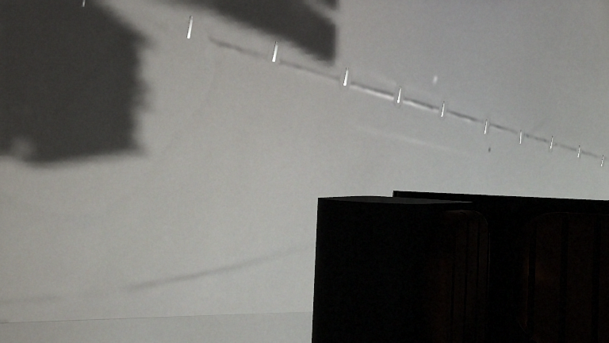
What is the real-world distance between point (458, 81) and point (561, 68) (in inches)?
4.79

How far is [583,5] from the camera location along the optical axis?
379mm

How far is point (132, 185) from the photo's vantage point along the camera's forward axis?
203mm

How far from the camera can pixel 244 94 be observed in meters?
0.23

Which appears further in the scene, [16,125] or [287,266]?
[287,266]

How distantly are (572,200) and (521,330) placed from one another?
1.9 cm

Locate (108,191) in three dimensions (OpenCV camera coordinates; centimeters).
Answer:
(-8.5, 0.9, 19.8)

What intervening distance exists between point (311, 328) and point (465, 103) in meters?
0.18

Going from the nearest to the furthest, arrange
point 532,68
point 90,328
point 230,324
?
1. point 90,328
2. point 230,324
3. point 532,68

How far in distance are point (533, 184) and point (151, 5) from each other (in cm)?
30.5

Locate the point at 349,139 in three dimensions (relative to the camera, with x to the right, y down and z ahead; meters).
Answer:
(0.026, -0.018, 0.264)

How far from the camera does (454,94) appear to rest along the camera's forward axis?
0.31m

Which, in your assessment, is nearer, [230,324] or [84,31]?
[84,31]

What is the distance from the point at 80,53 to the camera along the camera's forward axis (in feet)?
0.62

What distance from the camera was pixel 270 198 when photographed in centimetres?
24.0

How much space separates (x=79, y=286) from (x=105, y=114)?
0.07m

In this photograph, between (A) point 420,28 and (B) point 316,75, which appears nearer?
(B) point 316,75

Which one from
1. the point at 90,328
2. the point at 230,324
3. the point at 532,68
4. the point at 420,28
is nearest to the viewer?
the point at 90,328

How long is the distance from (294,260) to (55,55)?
150mm

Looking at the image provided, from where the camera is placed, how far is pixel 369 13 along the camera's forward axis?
265mm

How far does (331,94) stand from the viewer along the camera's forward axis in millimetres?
255

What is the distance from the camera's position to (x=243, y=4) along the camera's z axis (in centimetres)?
22.5

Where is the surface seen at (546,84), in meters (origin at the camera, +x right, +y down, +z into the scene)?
(0.191, -0.068, 0.360)
